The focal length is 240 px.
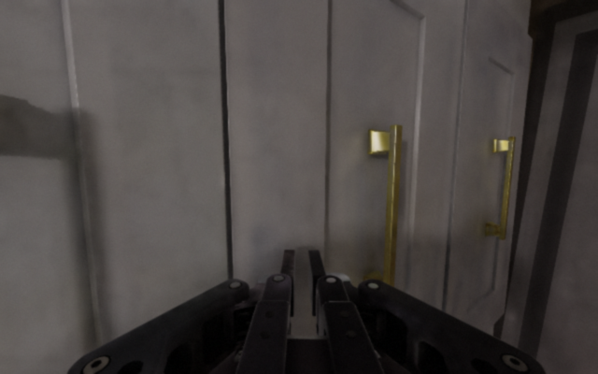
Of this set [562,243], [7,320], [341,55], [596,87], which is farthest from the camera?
[562,243]

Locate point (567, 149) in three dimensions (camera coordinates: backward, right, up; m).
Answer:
(-0.476, 0.540, 0.076)

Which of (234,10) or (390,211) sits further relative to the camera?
(390,211)

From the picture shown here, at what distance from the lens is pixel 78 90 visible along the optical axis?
0.095 m

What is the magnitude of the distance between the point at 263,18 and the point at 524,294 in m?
0.758

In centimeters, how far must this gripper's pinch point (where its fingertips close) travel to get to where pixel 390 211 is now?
8.8

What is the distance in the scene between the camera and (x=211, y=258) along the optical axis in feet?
0.433

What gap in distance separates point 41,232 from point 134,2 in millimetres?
104

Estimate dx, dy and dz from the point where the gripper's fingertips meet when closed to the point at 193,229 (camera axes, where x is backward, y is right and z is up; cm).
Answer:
(2.9, -5.8, 2.9)

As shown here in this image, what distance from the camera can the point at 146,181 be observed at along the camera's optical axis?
0.365 ft

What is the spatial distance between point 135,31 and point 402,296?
6.29 inches

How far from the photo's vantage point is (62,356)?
4.05 inches

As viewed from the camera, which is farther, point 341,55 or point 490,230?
point 490,230

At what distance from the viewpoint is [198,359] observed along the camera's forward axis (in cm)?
8.6

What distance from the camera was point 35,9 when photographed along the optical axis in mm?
90

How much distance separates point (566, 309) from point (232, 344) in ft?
2.386

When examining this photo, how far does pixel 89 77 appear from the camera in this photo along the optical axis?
0.097 m

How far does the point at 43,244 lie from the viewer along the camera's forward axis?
97 mm

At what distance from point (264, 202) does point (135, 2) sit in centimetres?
11.3

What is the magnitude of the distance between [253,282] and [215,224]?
0.157 feet

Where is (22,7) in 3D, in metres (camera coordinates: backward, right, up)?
(-0.088, -0.102, 0.066)

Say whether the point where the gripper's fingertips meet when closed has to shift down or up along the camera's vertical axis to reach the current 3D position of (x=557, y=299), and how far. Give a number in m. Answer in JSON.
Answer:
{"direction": "down", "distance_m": 0.187}

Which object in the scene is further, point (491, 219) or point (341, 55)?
point (491, 219)

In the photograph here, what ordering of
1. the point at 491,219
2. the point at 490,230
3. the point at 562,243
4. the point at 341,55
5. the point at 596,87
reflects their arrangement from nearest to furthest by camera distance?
1. the point at 341,55
2. the point at 490,230
3. the point at 491,219
4. the point at 596,87
5. the point at 562,243

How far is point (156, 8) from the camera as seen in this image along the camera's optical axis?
108 mm

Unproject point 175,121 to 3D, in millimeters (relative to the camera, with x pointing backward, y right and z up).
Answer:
(-116, -61, 32)

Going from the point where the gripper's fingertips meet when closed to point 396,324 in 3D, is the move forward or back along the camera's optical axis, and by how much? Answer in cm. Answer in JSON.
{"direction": "back", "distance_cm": 5.5}
